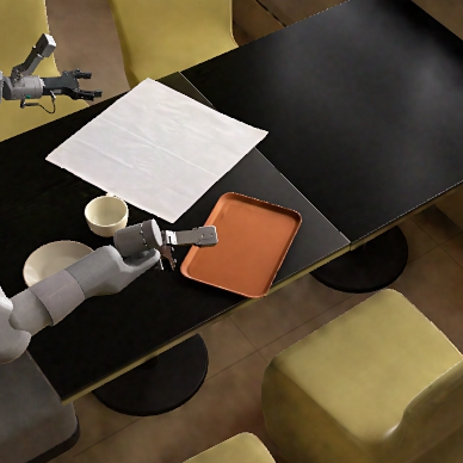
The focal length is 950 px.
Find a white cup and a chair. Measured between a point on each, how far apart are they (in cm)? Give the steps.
White cup: at (100, 209), depth ~ 234.3 cm
Chair: at (378, 382), depth ~ 245.8 cm
Gap in the image plane ~ 82.2 cm
Depth gap = 245.8 - 234.3 = 11.5 cm
Straight-line distance = sqrt(gap in the image plane**2 + depth gap**2) = sqrt(82.2**2 + 11.5**2) = 83.0 cm
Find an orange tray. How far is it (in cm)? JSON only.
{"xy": [226, 265], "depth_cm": 230.1}
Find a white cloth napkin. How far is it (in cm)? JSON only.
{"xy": [150, 146], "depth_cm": 254.1}
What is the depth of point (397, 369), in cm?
248.9
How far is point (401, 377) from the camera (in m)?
2.47
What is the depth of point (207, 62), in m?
2.79
